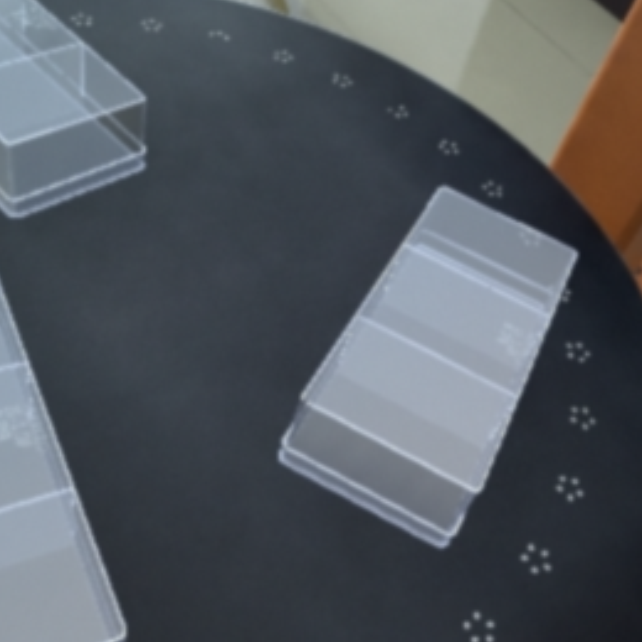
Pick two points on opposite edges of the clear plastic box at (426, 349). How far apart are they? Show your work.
True size ≈ 9.5 cm
Edge pixels: (355, 314), (518, 395)
Size in the image = √((518 − 355)² + (395 − 314)²) = 182 px
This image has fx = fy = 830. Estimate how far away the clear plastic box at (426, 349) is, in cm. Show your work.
Depth = focal length × true size / size in the image = 830 × 9.5 / 182 = 43.3 cm
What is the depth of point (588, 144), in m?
0.977
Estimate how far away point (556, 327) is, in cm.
55.6
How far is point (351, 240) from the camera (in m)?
0.564
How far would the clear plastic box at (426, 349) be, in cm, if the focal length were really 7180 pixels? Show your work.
Depth = focal length × true size / size in the image = 7180 × 9.5 / 182 = 374.8 cm
